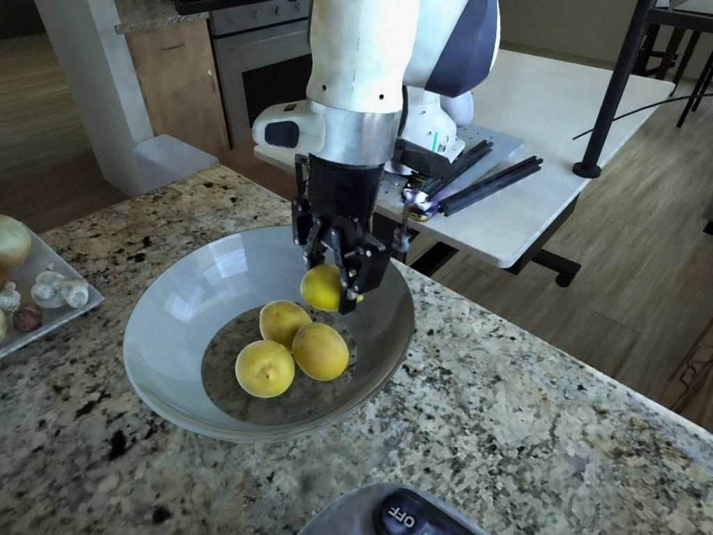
The real-world distance between the shallot near column 27, row 313 and the point at column 144, row 42 is approximately 1844 millimetres.
The actual distance between the yellow lemon near column 324, row 276 and the point at column 466, row 308 is close to 222 millimetres.
In this photo, of the point at column 632, row 368 and the yellow lemon near column 324, row 276, the more distant one is the point at column 632, row 368.
The distance separating the point at column 1, row 291 and the point at column 573, row 463 is roughly 702 millimetres.
The vector from the point at column 487, row 203 to the point at column 414, row 458 has a length of 613 millimetres.
Depth-wise, the point at column 144, row 42 exceeds the point at column 466, row 308 by 1362 millimetres.
Measured from the camera, the point at column 1, row 291 sits behind the point at column 414, row 458 by 129 millimetres.
In the comparison between the point at column 487, row 203 and the shallot near column 27, row 313, the closer to the camera is the shallot near column 27, row 313.
